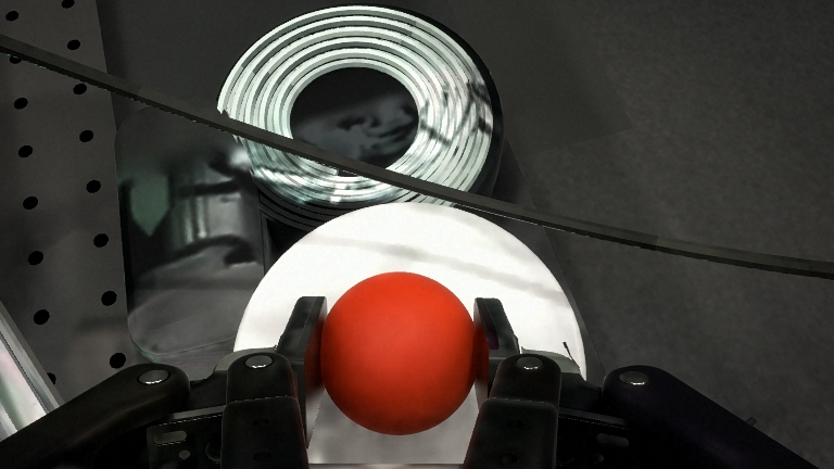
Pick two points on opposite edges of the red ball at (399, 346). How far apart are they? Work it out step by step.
Actual size ≈ 3.8 cm
Edge pixels: (399, 271), (399, 435)
Size in the image = 435 - 271 = 164 px
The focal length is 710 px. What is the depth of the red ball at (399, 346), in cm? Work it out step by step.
Depth = focal length * actual size / size in the image = 710 * 3.8 / 164 = 16.5 cm
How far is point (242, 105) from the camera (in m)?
0.28
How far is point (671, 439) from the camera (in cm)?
11.7
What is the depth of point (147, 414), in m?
0.12
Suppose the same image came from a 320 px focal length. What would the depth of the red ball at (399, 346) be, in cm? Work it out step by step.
Depth = focal length * actual size / size in the image = 320 * 3.8 / 164 = 7.4 cm
